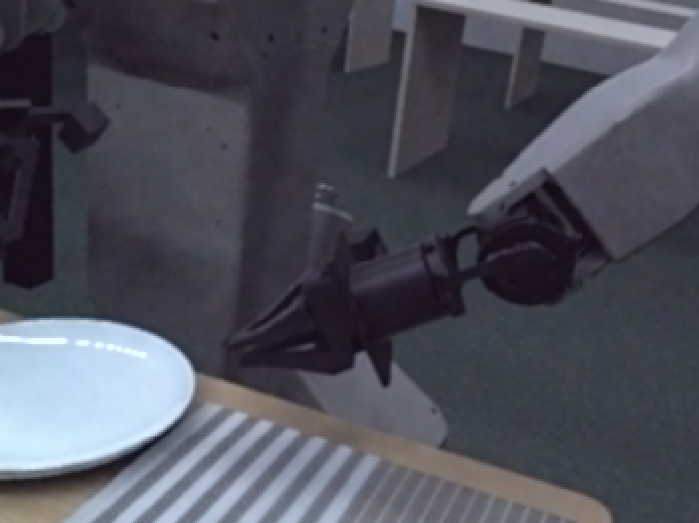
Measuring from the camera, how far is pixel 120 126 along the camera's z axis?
0.879 m

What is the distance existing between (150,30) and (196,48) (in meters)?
0.044

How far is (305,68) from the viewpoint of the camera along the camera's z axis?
88.2cm

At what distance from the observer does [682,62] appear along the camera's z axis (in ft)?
1.799

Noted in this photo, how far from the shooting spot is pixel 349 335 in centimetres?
60.1

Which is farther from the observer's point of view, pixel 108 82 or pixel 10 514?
pixel 108 82

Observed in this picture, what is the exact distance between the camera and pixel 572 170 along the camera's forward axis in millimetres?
547

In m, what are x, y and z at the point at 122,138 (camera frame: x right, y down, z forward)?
(-0.218, -0.122, 0.883)

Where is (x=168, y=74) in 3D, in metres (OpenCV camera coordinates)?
(-0.166, -0.176, 0.836)

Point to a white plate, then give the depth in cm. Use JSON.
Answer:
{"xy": [88, 394], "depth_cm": 68.2}

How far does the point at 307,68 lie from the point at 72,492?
47.0 cm

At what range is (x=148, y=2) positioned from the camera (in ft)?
2.499

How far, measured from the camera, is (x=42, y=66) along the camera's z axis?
211.6 centimetres

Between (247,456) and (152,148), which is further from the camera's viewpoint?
(152,148)

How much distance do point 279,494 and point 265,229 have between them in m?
0.353

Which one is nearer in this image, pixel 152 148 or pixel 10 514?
pixel 10 514

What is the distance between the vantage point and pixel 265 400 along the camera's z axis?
28.15 inches

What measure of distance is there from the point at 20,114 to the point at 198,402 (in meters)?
0.264
